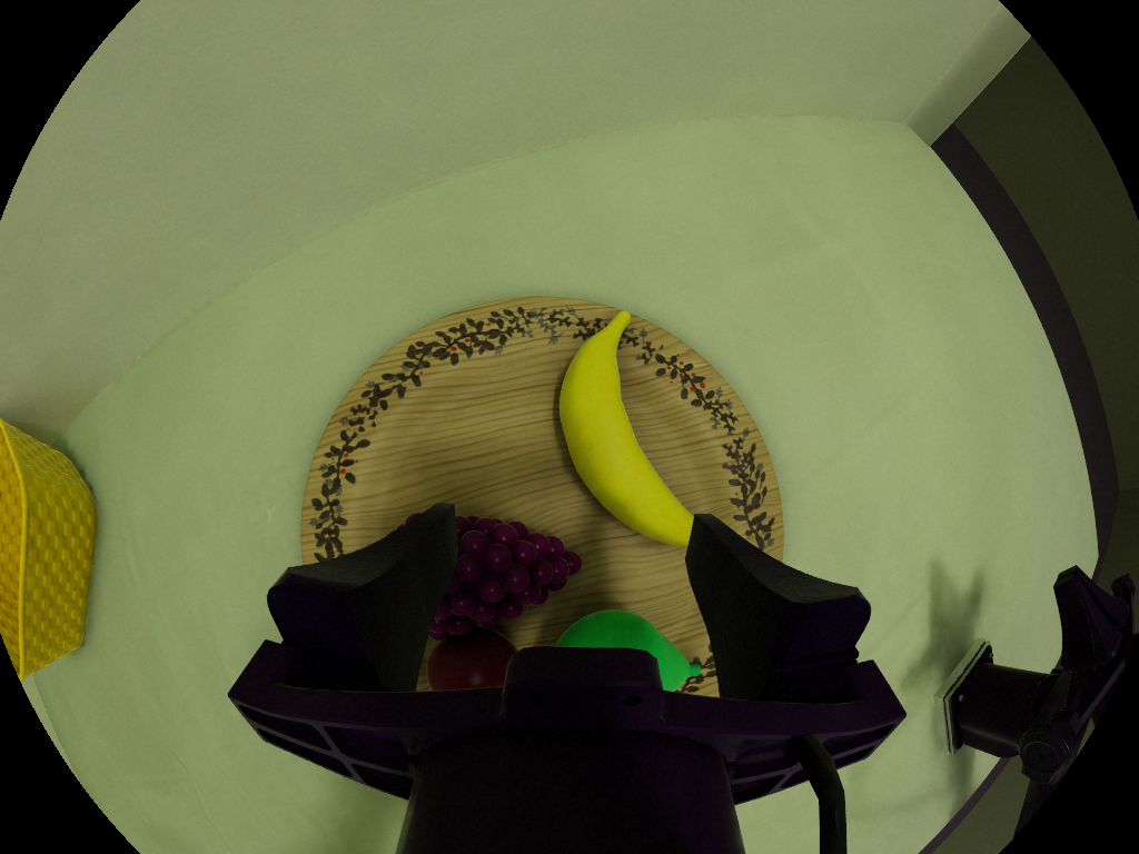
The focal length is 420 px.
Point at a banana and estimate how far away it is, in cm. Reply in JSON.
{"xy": [604, 456], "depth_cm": 21.3}
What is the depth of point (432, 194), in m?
0.293
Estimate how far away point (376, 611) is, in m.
0.079
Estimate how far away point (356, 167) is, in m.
0.241
